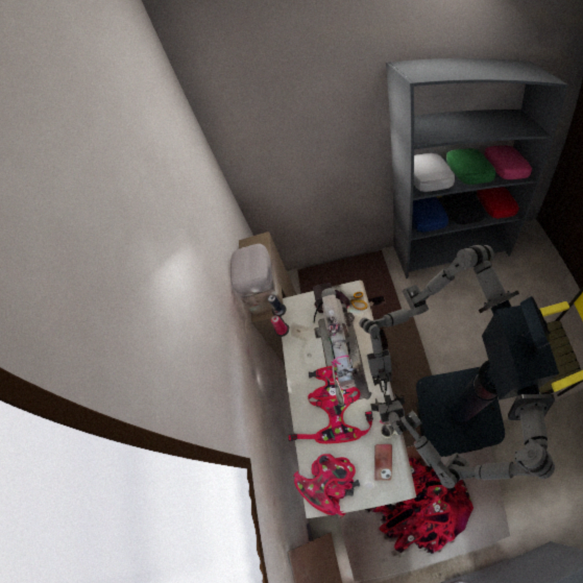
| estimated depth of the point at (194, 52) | 1.4 meters |
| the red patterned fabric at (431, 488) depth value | 1.6 meters |
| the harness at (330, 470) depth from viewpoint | 1.3 meters |
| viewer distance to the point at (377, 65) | 1.5 meters |
